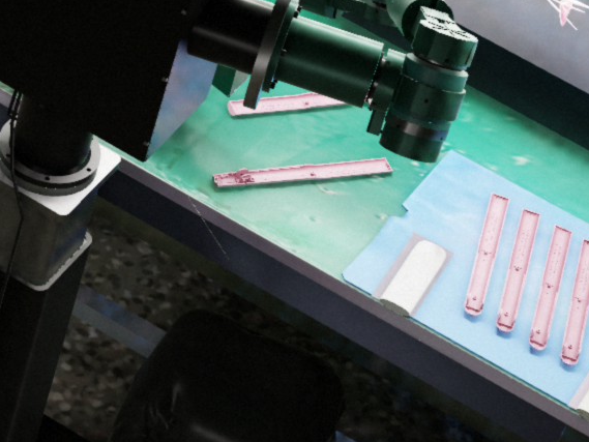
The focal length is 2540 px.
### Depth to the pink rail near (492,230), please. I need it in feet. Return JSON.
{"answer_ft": 12.4}

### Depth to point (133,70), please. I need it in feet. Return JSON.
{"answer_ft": 10.0}

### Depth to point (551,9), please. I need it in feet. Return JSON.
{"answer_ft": 13.2}

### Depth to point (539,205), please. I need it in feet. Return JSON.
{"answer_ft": 12.6}

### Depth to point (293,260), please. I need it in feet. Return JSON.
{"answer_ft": 11.9}

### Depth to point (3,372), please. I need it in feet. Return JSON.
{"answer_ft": 11.4}

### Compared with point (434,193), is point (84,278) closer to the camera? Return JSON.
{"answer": false}

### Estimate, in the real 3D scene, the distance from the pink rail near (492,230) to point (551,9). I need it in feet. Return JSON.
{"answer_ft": 1.4}

